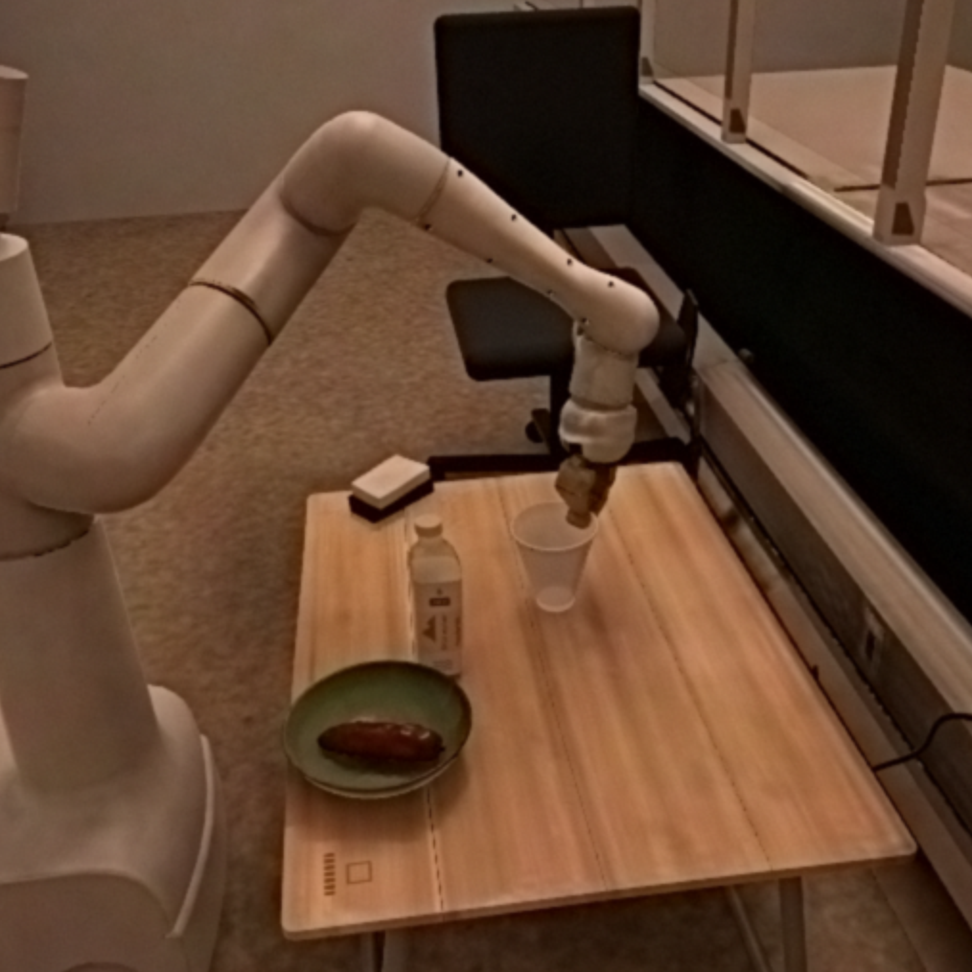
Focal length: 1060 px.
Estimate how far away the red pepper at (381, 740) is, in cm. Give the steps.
Actual size ≈ 13.9 cm
Edges: (316, 740), (442, 740)
Size in the image = 442 - 316 = 126 px
Depth = focal length × actual size / size in the image = 1060 × 13.9 / 126 = 116.9 cm
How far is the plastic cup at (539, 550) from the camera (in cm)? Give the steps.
Actual size ≈ 9.2 cm
Edges: (516, 543), (584, 565)
Size in the image = √((584 - 516)² + (565 - 543)²) = 71 px
Depth = focal length × actual size / size in the image = 1060 × 9.2 / 71 = 137.4 cm
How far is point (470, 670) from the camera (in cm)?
129.9
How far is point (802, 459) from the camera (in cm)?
182.3
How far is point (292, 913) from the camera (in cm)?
100.1
